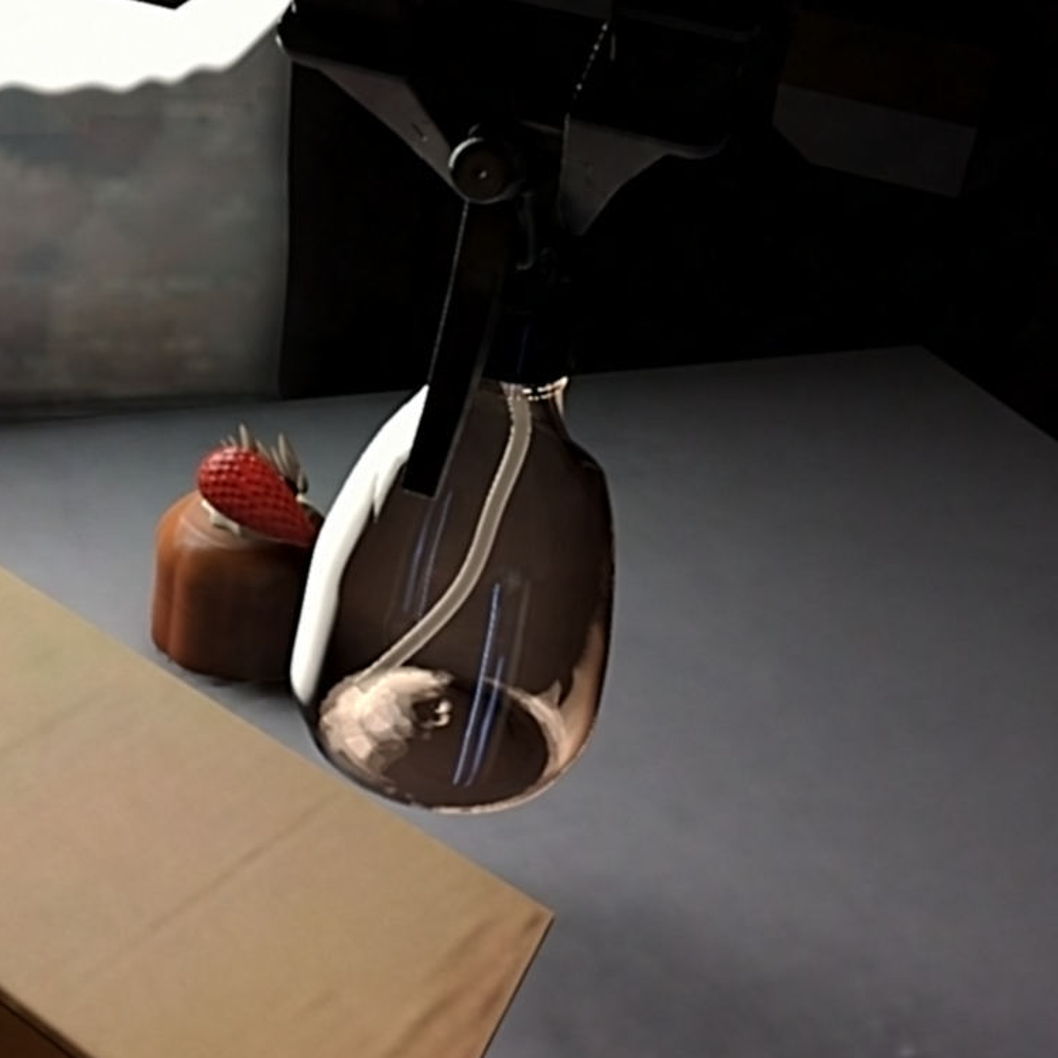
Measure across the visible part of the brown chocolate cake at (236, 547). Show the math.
True span ≈ 7.4 cm
Opposite edges: (206, 676), (261, 442)
Span in pixels = √((261 - 206)² + (676 - 442)²) = 240 px
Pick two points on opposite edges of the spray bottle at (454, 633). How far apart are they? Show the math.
True span ≈ 10.5 cm
Opposite edges: (420, 808), (505, 383)
Span in pixels = √((505 - 420)² + (808 - 383)²) = 433 px
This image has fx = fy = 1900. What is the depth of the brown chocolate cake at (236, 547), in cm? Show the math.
Depth = focal length · true span / span in pixels = 1900 · 7.4 / 240 = 58.6 cm
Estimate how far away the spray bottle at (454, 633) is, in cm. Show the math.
Depth = focal length · true span / span in pixels = 1900 · 10.5 / 433 = 46.1 cm
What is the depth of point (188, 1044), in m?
0.235
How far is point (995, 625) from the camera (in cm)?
67.6
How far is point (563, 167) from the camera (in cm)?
38.0
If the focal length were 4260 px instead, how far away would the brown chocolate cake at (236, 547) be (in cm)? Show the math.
Depth = focal length · true span / span in pixels = 4260 · 7.4 / 240 = 131.3 cm
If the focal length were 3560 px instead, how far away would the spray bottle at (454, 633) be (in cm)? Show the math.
Depth = focal length · true span / span in pixels = 3560 · 10.5 / 433 = 86.3 cm
